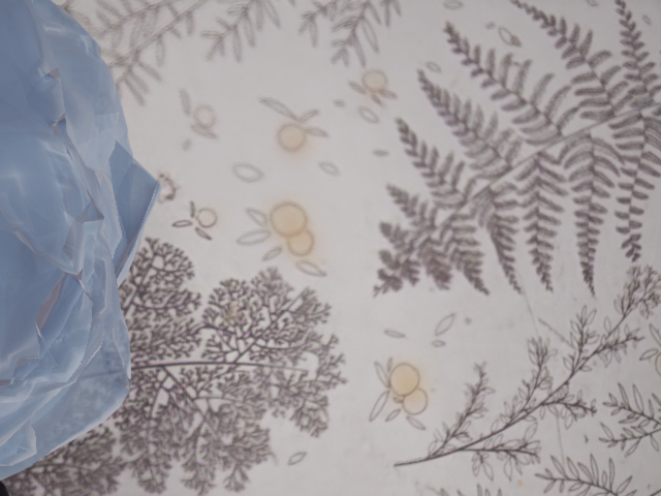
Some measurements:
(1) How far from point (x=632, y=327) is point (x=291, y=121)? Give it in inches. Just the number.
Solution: 5.5
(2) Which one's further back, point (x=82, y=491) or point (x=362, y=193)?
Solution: point (x=362, y=193)
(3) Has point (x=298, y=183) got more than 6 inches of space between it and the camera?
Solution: yes
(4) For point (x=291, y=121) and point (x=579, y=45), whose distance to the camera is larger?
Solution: point (x=579, y=45)
